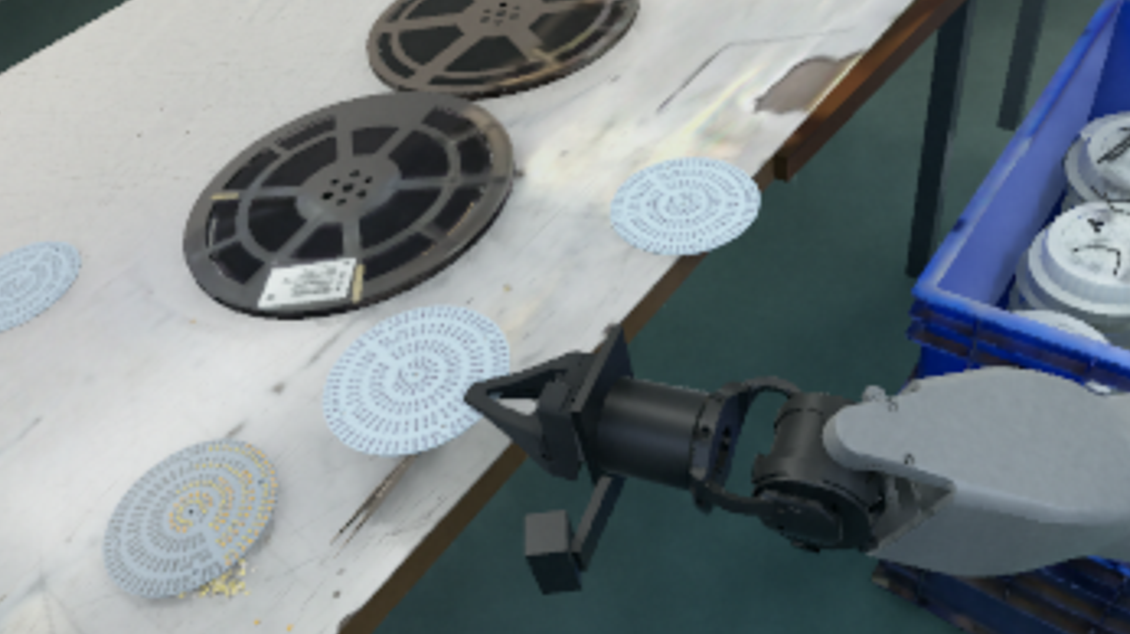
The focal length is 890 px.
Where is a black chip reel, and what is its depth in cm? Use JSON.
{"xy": [308, 204], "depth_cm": 84.8}
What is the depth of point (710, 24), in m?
0.962
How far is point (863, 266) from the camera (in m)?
1.769
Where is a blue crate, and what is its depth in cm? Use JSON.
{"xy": [1076, 625], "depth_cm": 109.8}
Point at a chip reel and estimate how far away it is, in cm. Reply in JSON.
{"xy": [435, 40], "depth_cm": 103.1}
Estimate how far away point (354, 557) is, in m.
0.584
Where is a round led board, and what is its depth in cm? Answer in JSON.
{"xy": [148, 557], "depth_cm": 61.0}
